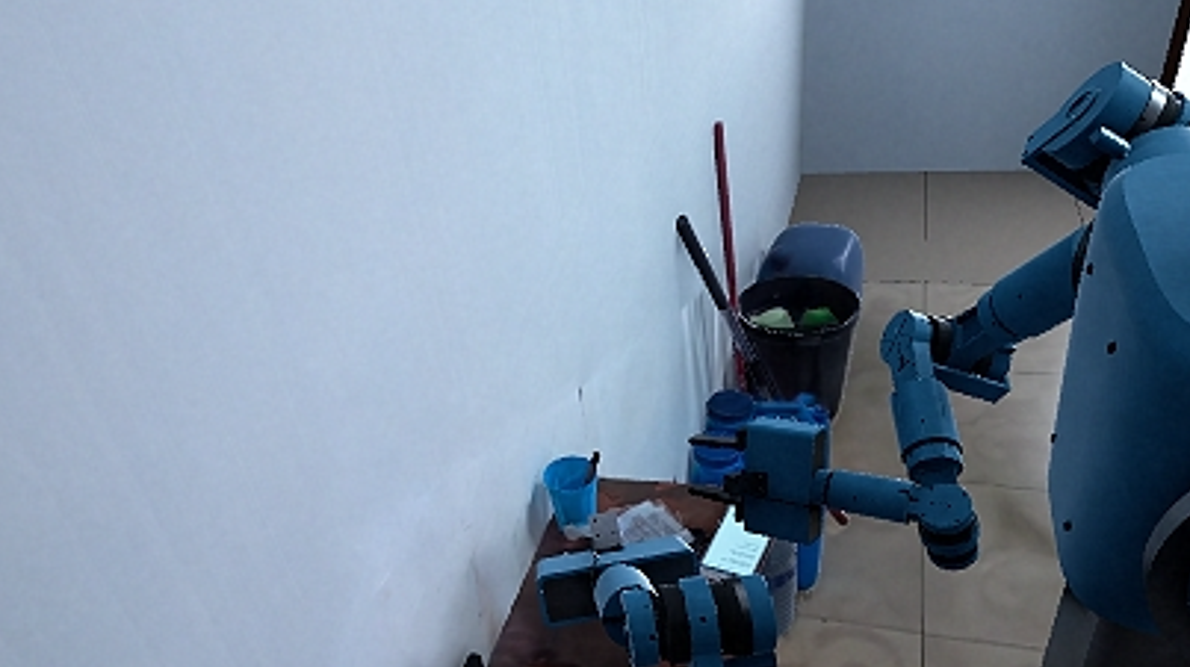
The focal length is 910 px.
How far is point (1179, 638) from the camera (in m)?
0.508
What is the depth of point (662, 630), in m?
0.626
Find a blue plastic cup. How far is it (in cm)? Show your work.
Position in the image: (562, 494)
Edges: (564, 457), (581, 524)
Size in pixels = sqrt((581 - 564)^2 + (524 - 457)^2) = 69 px
Real size: about 9.6 cm
Distance from the camera = focal length * real size / size in pixels = 910 * 9.6 / 69 = 126.6 cm
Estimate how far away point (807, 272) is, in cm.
296.0
